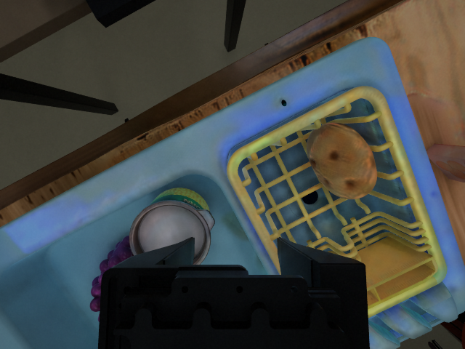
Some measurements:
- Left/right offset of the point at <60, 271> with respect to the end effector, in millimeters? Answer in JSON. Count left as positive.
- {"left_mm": 182}
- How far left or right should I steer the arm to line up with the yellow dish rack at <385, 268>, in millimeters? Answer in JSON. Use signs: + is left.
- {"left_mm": -131}
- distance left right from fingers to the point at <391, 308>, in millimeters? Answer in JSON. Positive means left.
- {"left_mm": -136}
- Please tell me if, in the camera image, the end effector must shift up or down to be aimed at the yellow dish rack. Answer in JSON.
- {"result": "down"}
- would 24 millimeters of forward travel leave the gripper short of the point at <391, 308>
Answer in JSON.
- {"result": true}
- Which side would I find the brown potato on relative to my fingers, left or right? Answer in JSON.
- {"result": "right"}
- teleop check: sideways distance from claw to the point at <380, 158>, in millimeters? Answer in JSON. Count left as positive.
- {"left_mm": -122}
